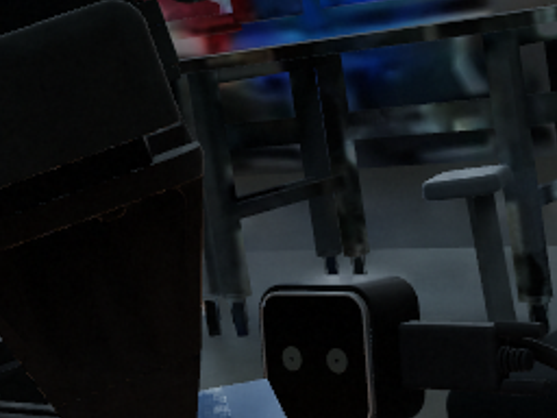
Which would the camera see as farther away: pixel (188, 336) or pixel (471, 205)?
pixel (471, 205)
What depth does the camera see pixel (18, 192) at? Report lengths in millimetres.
232 mm
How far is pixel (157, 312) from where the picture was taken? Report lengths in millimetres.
254 mm
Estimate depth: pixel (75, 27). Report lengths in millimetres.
199 mm
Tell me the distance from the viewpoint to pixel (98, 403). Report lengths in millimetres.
259 mm
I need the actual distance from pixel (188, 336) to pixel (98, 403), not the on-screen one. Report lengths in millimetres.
21 mm
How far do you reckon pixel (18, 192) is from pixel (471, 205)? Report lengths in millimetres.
1739 mm
